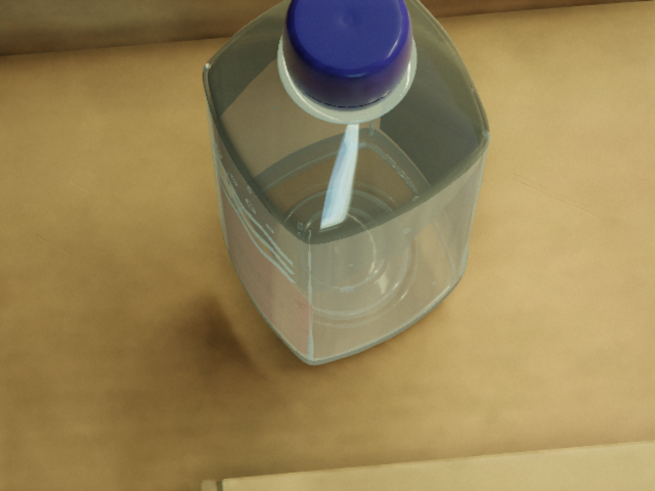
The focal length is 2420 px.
Judging from the image, how far is the spot at (82, 41) from the spot at (475, 249) (cm)?

They're about 13.6 cm apart.

At what distance from the camera does the spot at (136, 107) appear (cm)?

Depth: 73.6 cm.

At what distance from the camera does the spot at (82, 41) appear (cm)?

It's roughly 73.8 cm from the lens.

Q: distance between the spot at (507, 403) and the spot at (515, 109) (cm)?

It's about 9.2 cm.

